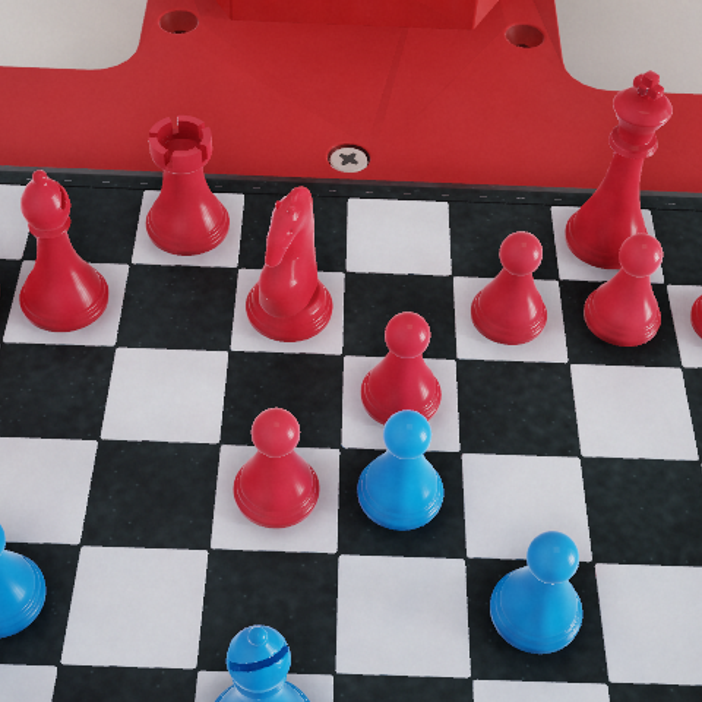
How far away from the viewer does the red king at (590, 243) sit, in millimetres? 253
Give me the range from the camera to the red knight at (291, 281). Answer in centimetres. 23.0
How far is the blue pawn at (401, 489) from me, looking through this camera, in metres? 0.209
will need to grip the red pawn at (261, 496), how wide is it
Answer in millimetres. 13
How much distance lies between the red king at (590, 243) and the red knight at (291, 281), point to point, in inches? 2.5
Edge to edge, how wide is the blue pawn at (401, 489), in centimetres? 1.3
